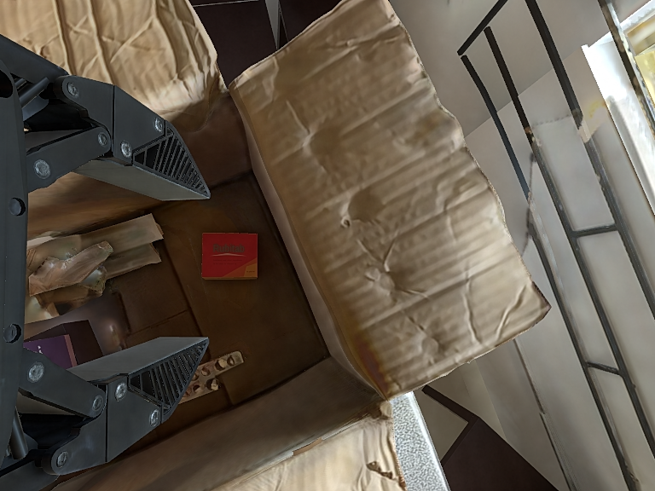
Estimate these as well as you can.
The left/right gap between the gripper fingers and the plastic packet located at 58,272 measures 0.26 m left.
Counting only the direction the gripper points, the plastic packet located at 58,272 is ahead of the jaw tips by 0.20 m.
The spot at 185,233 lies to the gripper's left.
